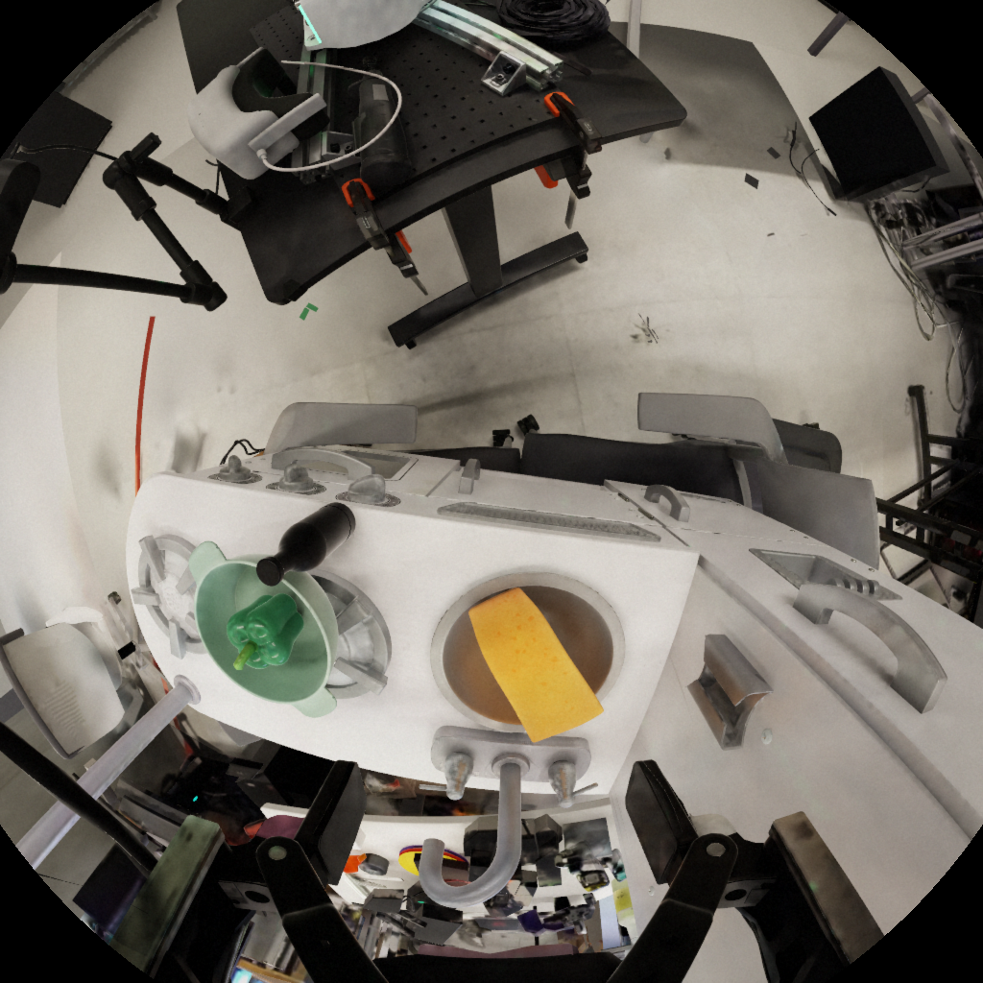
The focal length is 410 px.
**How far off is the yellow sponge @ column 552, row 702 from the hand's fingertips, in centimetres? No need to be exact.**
Around 16 centimetres

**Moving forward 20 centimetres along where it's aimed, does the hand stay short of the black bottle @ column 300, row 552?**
No

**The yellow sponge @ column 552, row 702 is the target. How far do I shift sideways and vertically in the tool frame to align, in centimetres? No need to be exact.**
Right: 4 centimetres and down: 7 centimetres

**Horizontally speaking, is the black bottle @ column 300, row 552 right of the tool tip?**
No

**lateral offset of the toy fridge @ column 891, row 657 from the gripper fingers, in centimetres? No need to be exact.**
Right: 22 centimetres

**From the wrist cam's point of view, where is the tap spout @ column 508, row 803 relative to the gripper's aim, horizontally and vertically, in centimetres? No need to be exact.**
Right: 1 centimetre; down: 18 centimetres

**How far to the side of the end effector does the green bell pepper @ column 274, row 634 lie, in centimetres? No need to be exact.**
Left: 15 centimetres

